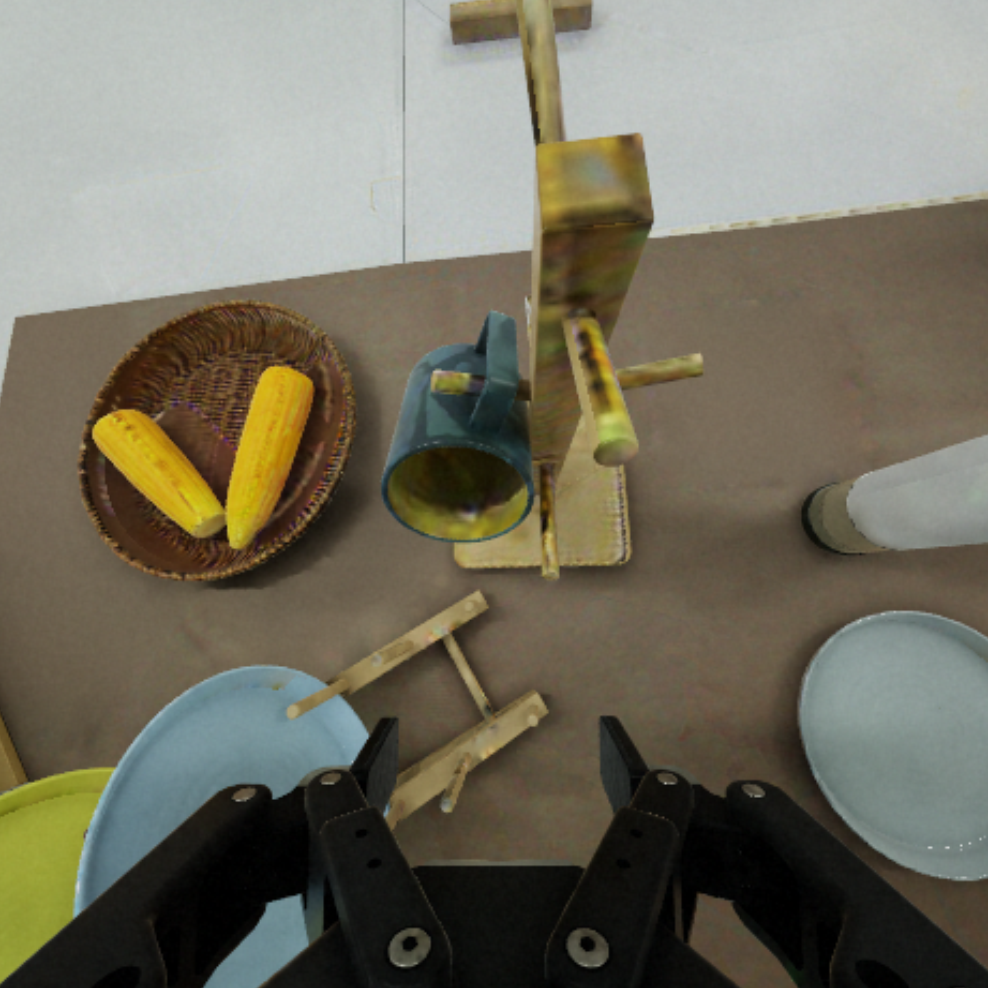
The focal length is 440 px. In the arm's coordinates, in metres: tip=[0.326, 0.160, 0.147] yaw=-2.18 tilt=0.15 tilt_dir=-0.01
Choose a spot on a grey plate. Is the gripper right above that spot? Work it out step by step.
Grey plate: pixel (929, 691)
Spot straight below the gripper: (522, 643)
Gap right in the image ≈ 0.329 m
Gap up in the image ≈ -0.033 m
Image right, in the arm's axes = (cos(yaw), sin(yaw)) = (cos(-2.18), sin(-2.18)) = (-0.572, -0.820)
Image up, in the arm's axes = (-sin(yaw), cos(yaw)) = (0.820, -0.572)
Move = gap right × image right + gap up × image up = 0.329 × (-0.572, -0.820) + (-0.033) × (0.820, -0.572) = (-0.215, -0.251) m
Goal = tip + move = (0.326, 0.160) + (-0.215, -0.251) = (0.111, -0.091) m
Distance to move = √((-0.215)² + (-0.251)²) = 0.330 m
Lined up (within 0.02 m)? 0.330 ≥ 0.02, so no
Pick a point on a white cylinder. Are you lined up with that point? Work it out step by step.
White cylinder: pixel (843, 519)
Spot straight below the gripper: (522, 643)
Gap right in the image ≈ 0.256 m
Gap up in the image ≈ 0.102 m
Image right, in the arm's axes = (cos(yaw), sin(yaw)) = (cos(-2.18), sin(-2.18)) = (-0.572, -0.820)
Image up, in the arm's axes = (-sin(yaw), cos(yaw)) = (0.820, -0.572)
Move = gap right × image right + gap up × image up = 0.256 × (-0.572, -0.820) + 0.102 × (0.820, -0.572) = (-0.063, -0.268) m
Goal = tip + move = (0.326, 0.160) + (-0.063, -0.268) = (0.263, -0.108) m
Distance to move = √((-0.063)² + (-0.268)²) = 0.275 m
Lined up (within 0.02 m)? 0.275 ≥ 0.02, so no
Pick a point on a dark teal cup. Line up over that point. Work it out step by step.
Dark teal cup: pixel (442, 472)
Spot straight below the gripper: (522, 643)
Gap right in the image ≈ -0.045 m
Gap up in the image ≈ 0.124 m
Image right, in the arm's axes = (cos(yaw), sin(yaw)) = (cos(-2.18), sin(-2.18)) = (-0.572, -0.820)
Image up, in the arm's axes = (-sin(yaw), cos(yaw)) = (0.820, -0.572)
Move = gap right × image right + gap up × image up = -0.045 × (-0.572, -0.820) + 0.124 × (0.820, -0.572) = (0.127, -0.034) m
Goal = tip + move = (0.326, 0.160) + (0.127, -0.034) = (0.453, 0.126) m
Distance to move = √(0.127² + (-0.034)²) = 0.131 m
Already lined up (within 0.02 m)? 0.131 ≥ 0.02, so no
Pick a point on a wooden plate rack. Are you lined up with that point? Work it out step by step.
Wooden plate rack: pixel (453, 761)
Spot straight below the gripper: (522, 643)
Gap right in the image ≈ -0.053 m
Gap up in the image ≈ -0.081 m
Image right, in the arm's axes = (cos(yaw), sin(yaw)) = (cos(-2.18), sin(-2.18)) = (-0.572, -0.820)
Image up, in the arm's axes = (-sin(yaw), cos(yaw)) = (0.820, -0.572)
Move = gap right × image right + gap up × image up = -0.053 × (-0.572, -0.820) + (-0.081) × (0.820, -0.572) = (-0.036, 0.090) m
Goal = tip + move = (0.326, 0.160) + (-0.036, 0.090) = (0.290, 0.250) m
Distance to move = √((-0.036)² + 0.090²) = 0.097 m
Lined up (within 0.02 m)? 0.097 ≥ 0.02, so no
